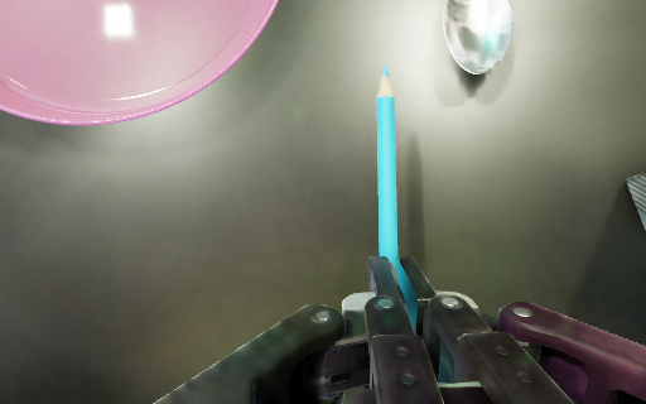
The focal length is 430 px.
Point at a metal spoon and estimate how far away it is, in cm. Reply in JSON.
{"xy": [466, 29], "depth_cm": 21.4}
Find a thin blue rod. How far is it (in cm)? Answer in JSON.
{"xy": [386, 174], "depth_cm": 16.9}
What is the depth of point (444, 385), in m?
0.093
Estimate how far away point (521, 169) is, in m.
0.213
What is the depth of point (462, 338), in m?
0.100
